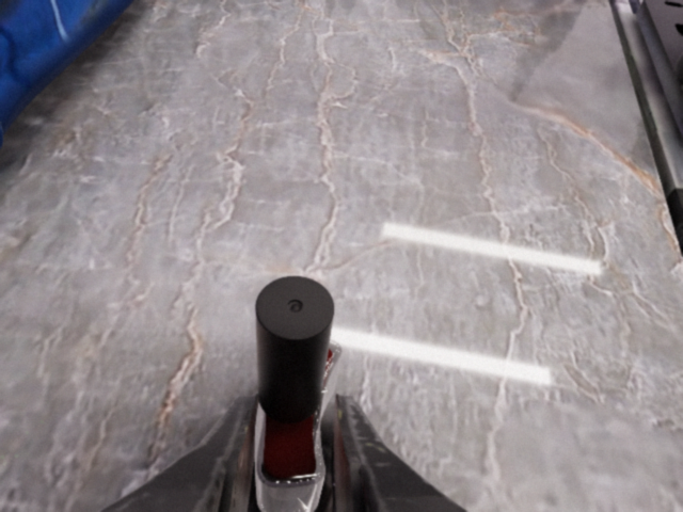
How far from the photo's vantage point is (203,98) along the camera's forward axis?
24.7 cm

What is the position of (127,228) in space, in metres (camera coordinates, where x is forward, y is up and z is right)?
(0.193, 0.010, -0.077)

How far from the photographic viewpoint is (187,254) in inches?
7.39

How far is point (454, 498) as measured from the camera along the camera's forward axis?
0.143 meters

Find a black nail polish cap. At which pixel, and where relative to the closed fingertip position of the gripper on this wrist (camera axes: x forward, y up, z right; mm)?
(291, 301), offset (-36, 27, 3)

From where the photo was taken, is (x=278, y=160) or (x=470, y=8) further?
(x=470, y=8)

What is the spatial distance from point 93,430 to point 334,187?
0.401 ft

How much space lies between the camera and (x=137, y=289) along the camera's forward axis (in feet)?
0.578

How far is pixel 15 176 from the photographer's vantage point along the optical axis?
0.204m

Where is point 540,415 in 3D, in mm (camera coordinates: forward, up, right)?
(161, -48, 60)

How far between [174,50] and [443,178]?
6.02 inches

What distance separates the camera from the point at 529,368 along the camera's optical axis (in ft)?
0.561

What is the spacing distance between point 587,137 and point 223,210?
6.91 inches

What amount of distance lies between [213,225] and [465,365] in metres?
0.102

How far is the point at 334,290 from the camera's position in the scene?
184mm

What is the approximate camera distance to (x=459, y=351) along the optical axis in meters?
0.173

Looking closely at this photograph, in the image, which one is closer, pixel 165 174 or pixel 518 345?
pixel 518 345

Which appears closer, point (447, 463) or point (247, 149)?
point (447, 463)
